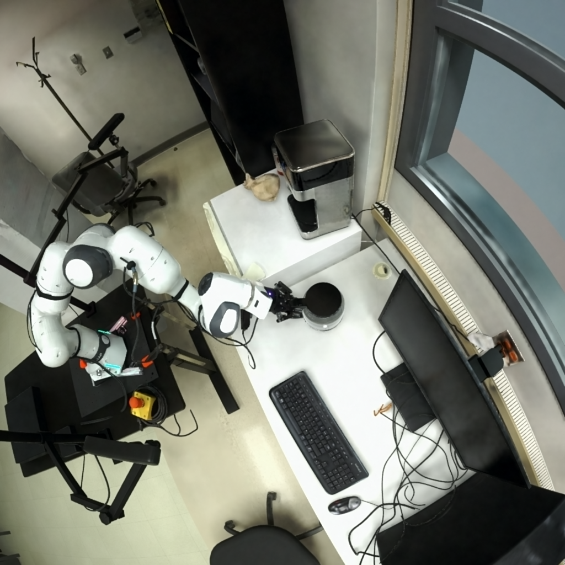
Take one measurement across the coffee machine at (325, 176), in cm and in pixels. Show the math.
Physical size ≈ 20.2 cm
Edges: (288, 185), (354, 171)
Size in the image = √((354 - 288)² + (185 - 171)²) = 67 px
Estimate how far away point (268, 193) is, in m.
1.12
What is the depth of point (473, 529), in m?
0.43
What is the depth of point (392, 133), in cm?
75.0
